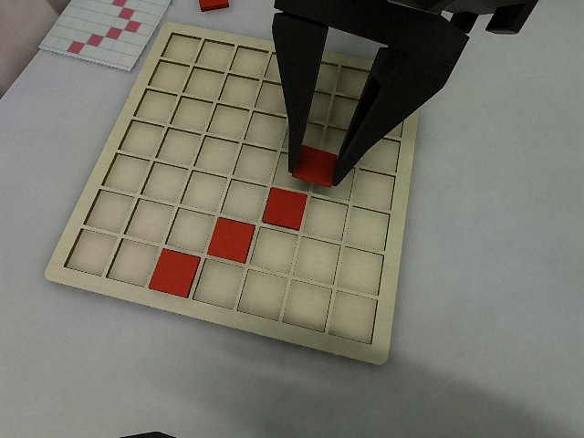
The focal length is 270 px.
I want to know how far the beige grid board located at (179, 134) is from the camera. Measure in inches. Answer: 8.1
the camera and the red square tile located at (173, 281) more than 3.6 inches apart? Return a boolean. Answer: True
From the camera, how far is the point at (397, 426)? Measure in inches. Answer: 6.3
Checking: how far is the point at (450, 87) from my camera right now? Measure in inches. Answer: 8.8
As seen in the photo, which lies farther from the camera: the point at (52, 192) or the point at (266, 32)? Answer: point at (266, 32)
